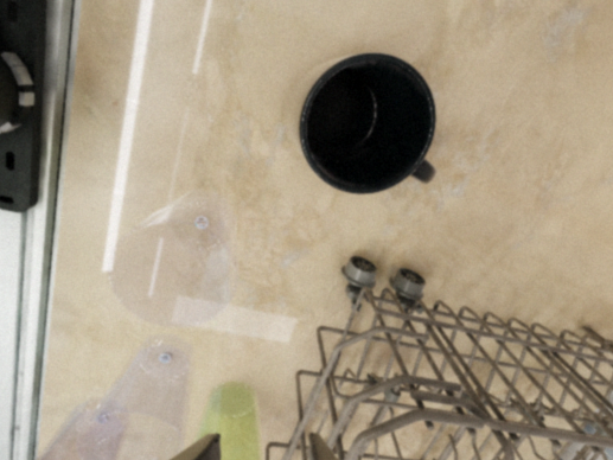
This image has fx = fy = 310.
> Not the length, the width: how wide is the black cup at (x=334, y=115)?
Options: 84 mm | 184 mm
84 mm
> How far into the scene is the black cup at (x=334, y=115), counting from the camera?
Options: 258 mm | 121 mm
258 mm
